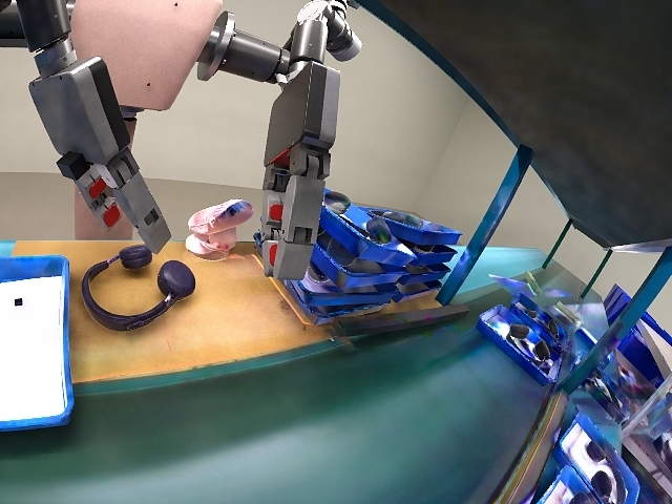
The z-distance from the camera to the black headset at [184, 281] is 46.1 centimeters.
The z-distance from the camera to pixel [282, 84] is 60.8 centimeters.
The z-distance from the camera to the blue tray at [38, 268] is 33.4 centimeters.
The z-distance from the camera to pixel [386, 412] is 43.7 centimeters.
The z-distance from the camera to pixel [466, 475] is 35.7 centimeters.
